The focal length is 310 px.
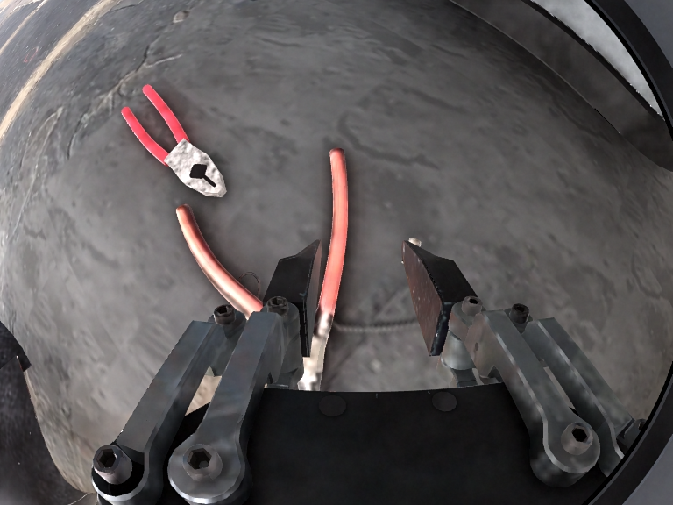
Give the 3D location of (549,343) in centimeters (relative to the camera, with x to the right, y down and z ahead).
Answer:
(4.4, 1.9, 5.1)

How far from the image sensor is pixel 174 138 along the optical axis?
0.241m

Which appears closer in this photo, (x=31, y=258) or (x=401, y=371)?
(x=401, y=371)

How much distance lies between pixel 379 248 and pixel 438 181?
0.239 ft

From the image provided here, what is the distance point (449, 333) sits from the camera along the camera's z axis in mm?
75

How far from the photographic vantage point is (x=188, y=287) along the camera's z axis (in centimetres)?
21.3

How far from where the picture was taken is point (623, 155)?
8.99 inches

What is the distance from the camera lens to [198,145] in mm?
238

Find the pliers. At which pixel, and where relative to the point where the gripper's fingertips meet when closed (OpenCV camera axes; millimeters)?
[315, 364], offset (-25, 74, 46)

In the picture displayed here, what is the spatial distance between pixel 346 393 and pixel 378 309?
16.0cm

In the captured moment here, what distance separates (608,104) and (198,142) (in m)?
0.362

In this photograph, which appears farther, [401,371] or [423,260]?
[401,371]

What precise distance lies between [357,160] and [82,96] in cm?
37.7

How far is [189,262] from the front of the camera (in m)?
0.217

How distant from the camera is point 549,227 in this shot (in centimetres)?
21.5

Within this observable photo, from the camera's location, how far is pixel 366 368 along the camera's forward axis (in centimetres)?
19.9

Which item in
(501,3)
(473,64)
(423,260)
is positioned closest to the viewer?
(423,260)

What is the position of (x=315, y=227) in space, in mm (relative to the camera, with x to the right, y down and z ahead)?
(-15, -18, 220)
